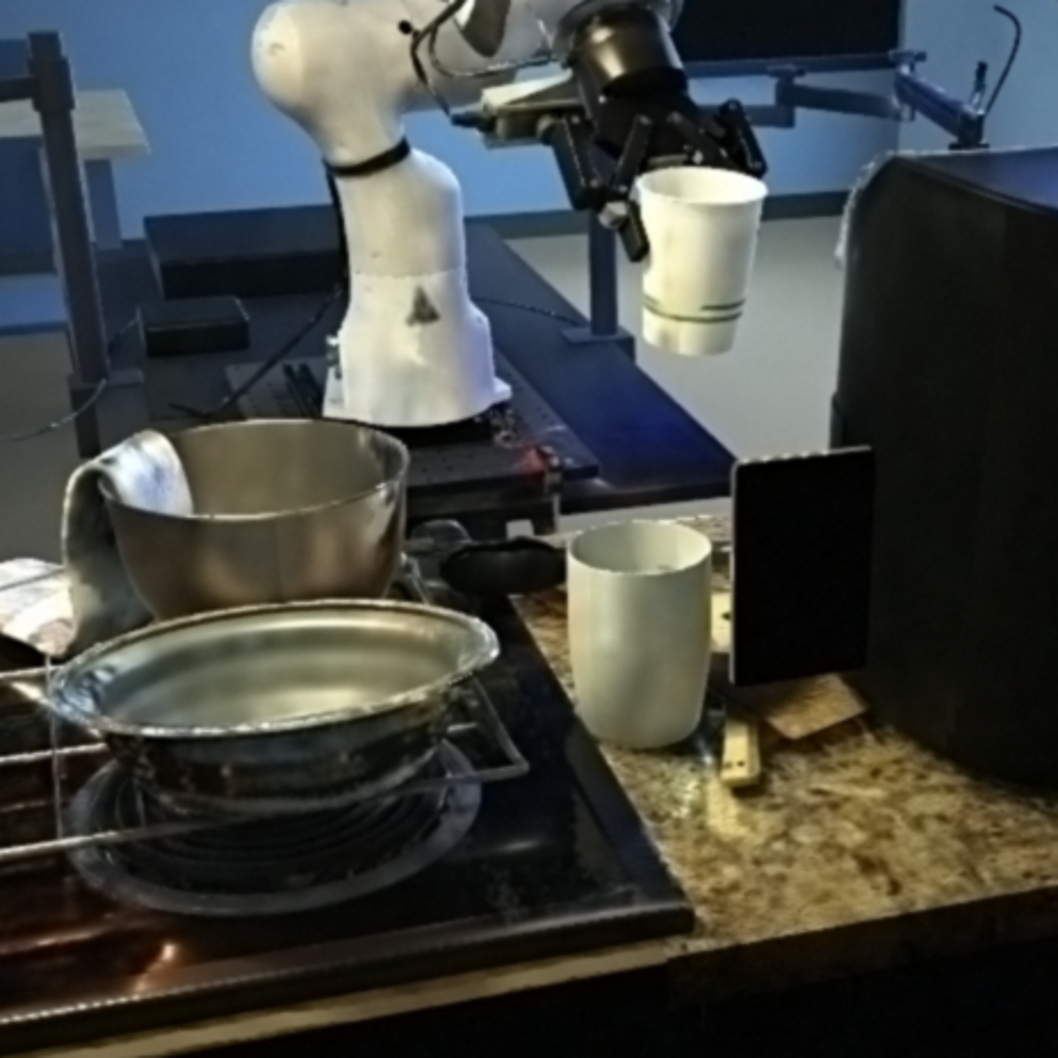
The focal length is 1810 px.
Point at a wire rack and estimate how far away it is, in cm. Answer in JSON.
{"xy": [30, 853], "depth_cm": 95.0}
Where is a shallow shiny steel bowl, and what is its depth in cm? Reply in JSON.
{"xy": [331, 687], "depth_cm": 108.8}
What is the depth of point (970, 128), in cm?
168.1
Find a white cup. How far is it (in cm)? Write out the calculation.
Location: (701, 267)
Edge pixels: (701, 166), (701, 355)
Apparent span = 355 − 166 = 189 px
Actual span ≈ 13.4 cm
Distance = focal length × actual span ÷ apparent span = 1810 × 13.4 ÷ 189 = 128.3 cm
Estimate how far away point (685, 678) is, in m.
1.120
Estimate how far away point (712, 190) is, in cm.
125.3
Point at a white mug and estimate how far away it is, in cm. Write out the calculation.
Location: (664, 584)
Edge pixels: (639, 520), (639, 747)
Apparent span = 747 − 520 = 227 px
Actual span ≈ 14.7 cm
Distance = focal length × actual span ÷ apparent span = 1810 × 14.7 ÷ 227 = 117.2 cm
